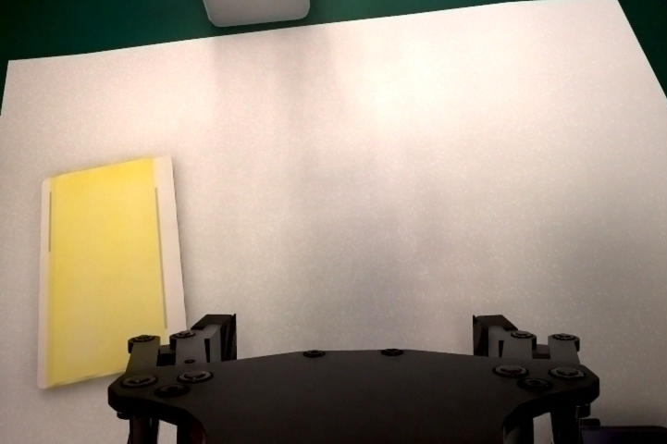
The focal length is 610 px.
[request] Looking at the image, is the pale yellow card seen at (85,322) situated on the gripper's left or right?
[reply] The answer is left.
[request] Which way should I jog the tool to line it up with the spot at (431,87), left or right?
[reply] I'd say right.
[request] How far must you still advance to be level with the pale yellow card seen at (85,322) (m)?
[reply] 0.036 meters more.
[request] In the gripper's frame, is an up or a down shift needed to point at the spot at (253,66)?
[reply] The gripper should go up.
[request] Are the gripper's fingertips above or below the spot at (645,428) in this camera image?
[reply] In the camera image, the gripper's fingertips are above the spot at (645,428).
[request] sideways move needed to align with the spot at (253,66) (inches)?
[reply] I'd say 1.8 inches to the left.
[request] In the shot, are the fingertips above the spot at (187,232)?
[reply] No.
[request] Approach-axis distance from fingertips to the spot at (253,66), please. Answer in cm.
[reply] Approx. 9.3 centimeters.
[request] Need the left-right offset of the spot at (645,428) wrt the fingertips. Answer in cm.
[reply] Something like 9.2 centimeters to the right.
